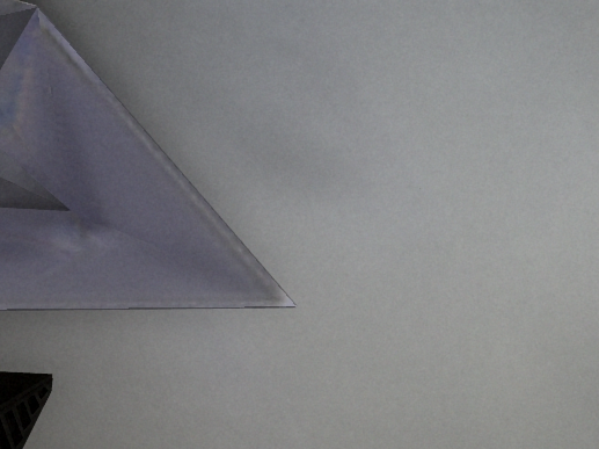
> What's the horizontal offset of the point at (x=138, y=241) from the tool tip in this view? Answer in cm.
Estimate: 2.0 centimeters right.
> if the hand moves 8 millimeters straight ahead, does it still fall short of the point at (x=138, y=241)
yep
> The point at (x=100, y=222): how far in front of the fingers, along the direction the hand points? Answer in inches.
Approx. 1.0 inches.
